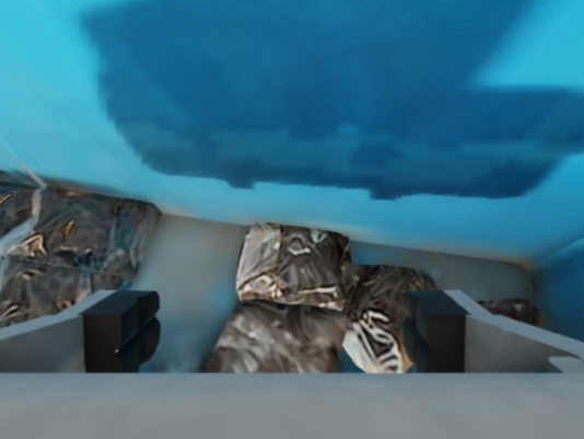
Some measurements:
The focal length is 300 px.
* **camera-to-packed plastic packet located at (60, 237) distance:** 220 millimeters.
* **estimated depth of the spot at pixel (280, 336):** 189 millimeters.
* **the spot at pixel (54, 339) z-depth:** 67 millimeters.
* **the spot at pixel (191, 326) camera depth:** 213 millimeters.
* **deeper of the spot at pixel (86, 304) and the spot at pixel (373, 108):** The spot at pixel (373, 108).
* **depth at the spot at pixel (129, 22):** 97 millimeters.
* **the spot at pixel (515, 58) camera distance:** 82 millimeters.
